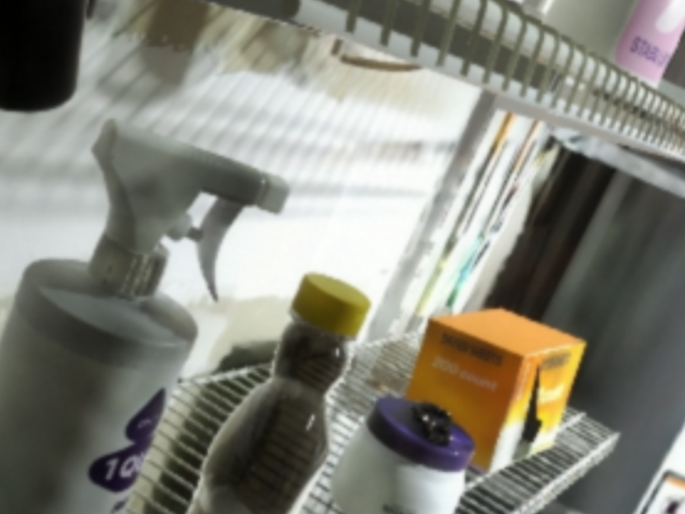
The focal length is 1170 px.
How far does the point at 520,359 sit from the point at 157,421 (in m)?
0.596

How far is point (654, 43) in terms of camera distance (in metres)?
0.765

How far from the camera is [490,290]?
1976mm

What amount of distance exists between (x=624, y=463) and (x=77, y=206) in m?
1.152

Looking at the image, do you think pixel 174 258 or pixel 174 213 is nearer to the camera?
pixel 174 213

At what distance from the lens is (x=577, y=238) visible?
2.371 metres

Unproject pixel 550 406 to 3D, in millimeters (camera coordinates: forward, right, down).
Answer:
(1188, 214, 154)

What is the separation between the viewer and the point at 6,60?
0.359 metres

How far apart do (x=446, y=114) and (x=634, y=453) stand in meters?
0.667

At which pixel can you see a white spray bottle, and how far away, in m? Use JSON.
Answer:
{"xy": [38, 465], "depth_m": 0.505}

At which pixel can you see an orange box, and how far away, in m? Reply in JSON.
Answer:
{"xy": [488, 374], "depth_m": 1.086}

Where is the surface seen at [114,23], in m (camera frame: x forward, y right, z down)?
(0.788, -0.149, -0.153)

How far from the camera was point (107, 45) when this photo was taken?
2.597 feet

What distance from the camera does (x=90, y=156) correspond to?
83.2 cm

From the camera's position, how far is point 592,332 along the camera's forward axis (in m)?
1.797

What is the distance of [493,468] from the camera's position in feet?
3.594

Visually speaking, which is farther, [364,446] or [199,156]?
[364,446]

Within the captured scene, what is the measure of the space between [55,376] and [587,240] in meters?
1.495
